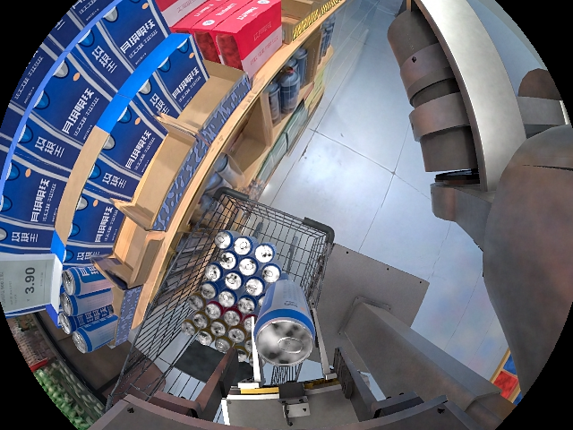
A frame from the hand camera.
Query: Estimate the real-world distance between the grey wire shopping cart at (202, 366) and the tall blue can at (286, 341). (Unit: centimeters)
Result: 58.6 centimeters.
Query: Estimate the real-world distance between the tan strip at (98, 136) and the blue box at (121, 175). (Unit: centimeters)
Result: 11.0 centimeters.
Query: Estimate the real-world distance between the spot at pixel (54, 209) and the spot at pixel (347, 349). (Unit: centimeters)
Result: 109.9 centimeters.
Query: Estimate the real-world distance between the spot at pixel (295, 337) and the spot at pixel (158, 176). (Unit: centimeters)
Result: 46.6 centimeters.
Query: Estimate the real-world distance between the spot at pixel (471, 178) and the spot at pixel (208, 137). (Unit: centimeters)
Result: 46.0 centimeters.
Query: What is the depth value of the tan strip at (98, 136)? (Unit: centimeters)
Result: 27.1 centimeters.
